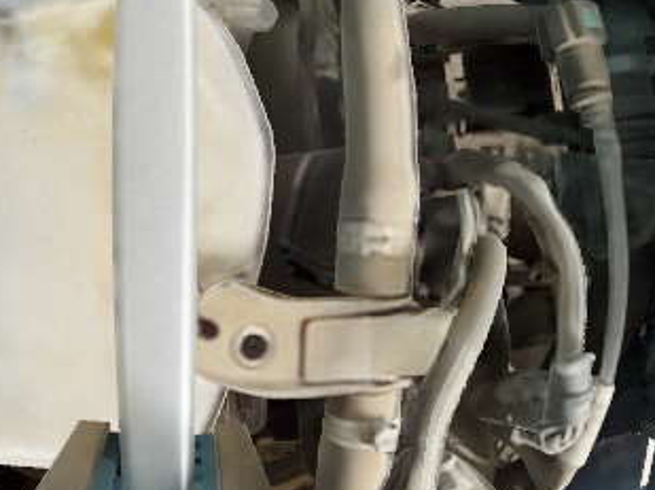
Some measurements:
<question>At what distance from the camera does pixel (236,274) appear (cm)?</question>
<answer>13.8 centimeters</answer>
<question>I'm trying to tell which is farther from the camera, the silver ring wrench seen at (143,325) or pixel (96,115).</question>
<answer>Pixel (96,115)</answer>
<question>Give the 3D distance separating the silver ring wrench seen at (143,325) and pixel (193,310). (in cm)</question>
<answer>0.6 centimeters</answer>
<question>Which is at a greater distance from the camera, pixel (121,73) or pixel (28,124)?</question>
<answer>Pixel (28,124)</answer>
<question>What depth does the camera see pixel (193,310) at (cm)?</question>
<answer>6.1 centimeters</answer>
